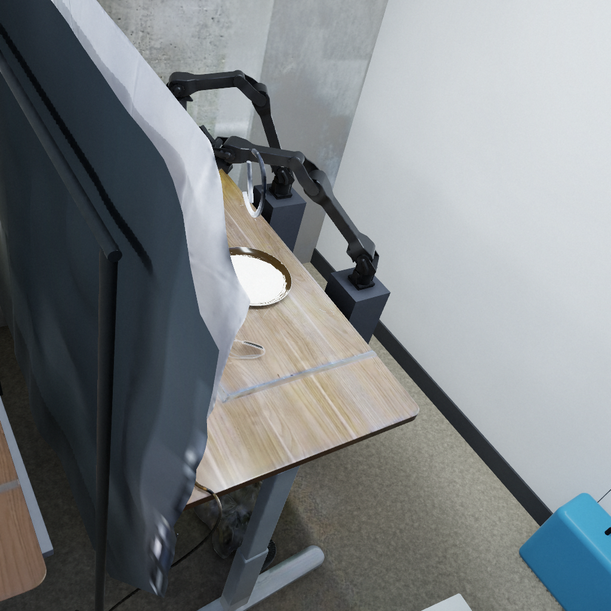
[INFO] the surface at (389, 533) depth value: 7.5 feet
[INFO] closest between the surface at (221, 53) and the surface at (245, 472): the surface at (245, 472)
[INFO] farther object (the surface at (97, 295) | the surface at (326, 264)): the surface at (326, 264)
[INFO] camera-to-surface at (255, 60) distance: 7.8 feet
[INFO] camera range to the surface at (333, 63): 8.4 feet
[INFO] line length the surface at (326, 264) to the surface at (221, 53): 4.2 feet
